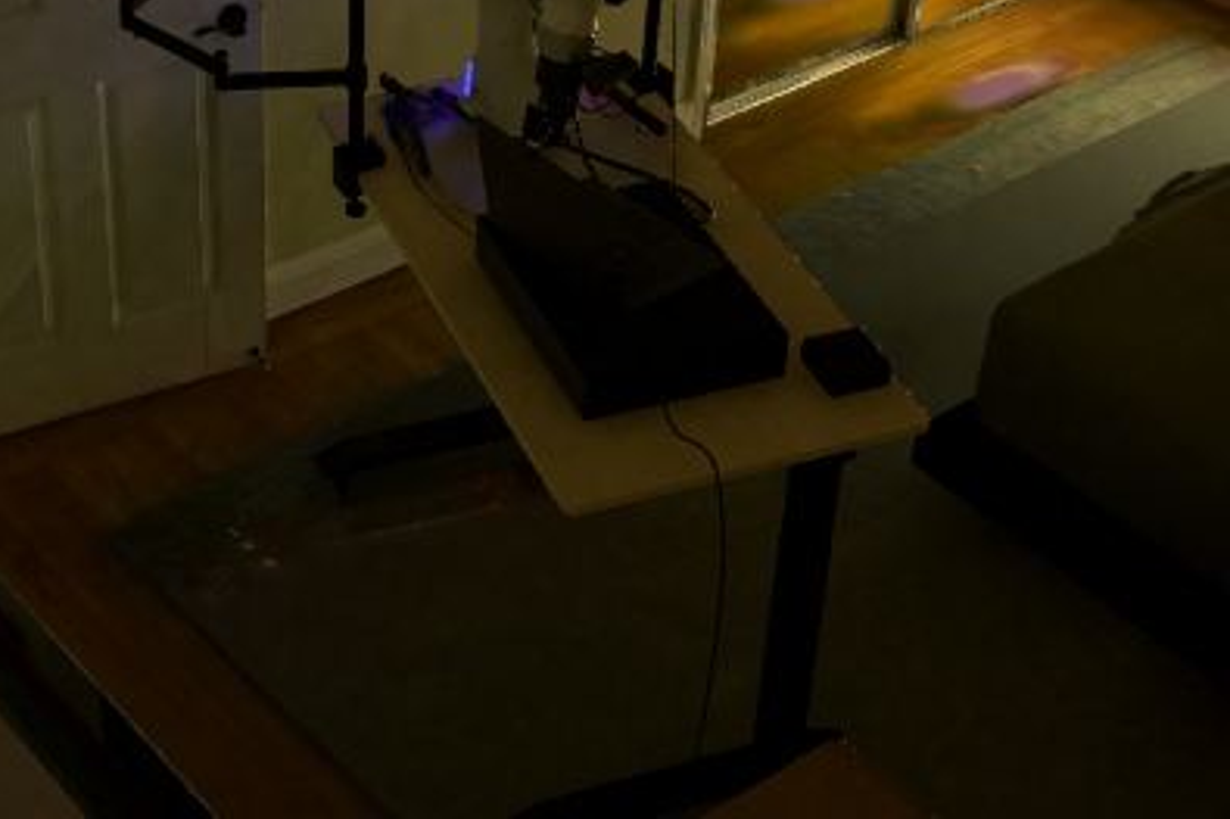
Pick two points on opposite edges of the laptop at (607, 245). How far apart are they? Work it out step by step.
Real span ~ 39.4 cm
Endpoints: (479, 162), (679, 292)
Span in the image = sqrt((679 - 479)**2 + (292 - 162)**2) = 239 px
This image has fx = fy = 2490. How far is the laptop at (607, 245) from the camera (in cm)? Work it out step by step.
Depth = focal length * real span / span in the image = 2490 * 39.4 / 239 = 410.5 cm
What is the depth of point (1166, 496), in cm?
460.3
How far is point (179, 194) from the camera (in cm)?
510.7
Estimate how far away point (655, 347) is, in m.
3.940
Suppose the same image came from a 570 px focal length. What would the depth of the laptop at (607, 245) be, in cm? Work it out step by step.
Depth = focal length * real span / span in the image = 570 * 39.4 / 239 = 94.0 cm
